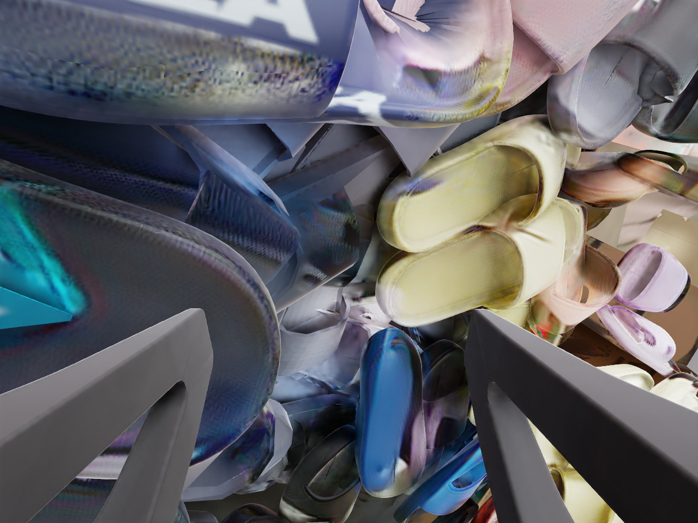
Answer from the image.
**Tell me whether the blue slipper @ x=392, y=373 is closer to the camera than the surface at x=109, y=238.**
No.

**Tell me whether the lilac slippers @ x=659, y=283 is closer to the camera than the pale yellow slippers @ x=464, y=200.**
No.

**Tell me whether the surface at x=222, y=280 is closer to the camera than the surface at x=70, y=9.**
No.

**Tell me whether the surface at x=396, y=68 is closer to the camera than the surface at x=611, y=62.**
Yes.

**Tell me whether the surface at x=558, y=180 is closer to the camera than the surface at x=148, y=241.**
No.

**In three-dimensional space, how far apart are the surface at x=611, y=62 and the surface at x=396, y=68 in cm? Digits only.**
28.6

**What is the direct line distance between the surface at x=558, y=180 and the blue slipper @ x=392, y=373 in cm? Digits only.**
24.9

